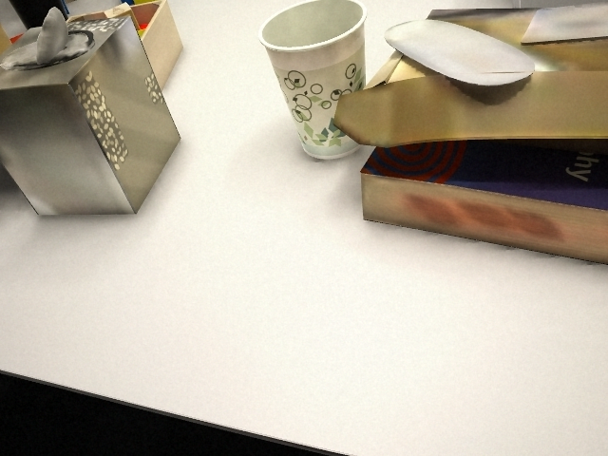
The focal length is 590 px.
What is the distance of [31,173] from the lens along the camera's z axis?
506 millimetres

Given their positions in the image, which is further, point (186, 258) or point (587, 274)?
point (186, 258)

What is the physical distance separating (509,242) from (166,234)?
270 millimetres

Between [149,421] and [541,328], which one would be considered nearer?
[541,328]

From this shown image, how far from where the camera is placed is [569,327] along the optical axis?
352 mm

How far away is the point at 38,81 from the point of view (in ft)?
1.457

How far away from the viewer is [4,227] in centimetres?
54.5

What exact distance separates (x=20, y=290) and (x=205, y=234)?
15.6 centimetres

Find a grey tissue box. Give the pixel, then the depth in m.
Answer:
[70, 128], 0.461 m

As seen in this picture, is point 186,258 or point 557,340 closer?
point 557,340

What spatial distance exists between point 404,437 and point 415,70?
0.240m

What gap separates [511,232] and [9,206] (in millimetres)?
459

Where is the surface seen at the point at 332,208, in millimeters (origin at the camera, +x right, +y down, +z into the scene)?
(23, -16, 473)

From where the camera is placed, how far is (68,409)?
4.060ft

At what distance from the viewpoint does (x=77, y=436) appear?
1.186 m

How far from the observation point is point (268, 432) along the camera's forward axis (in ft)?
1.118

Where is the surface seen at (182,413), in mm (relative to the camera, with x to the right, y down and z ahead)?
(-74, 114, 361)

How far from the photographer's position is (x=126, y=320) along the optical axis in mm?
428
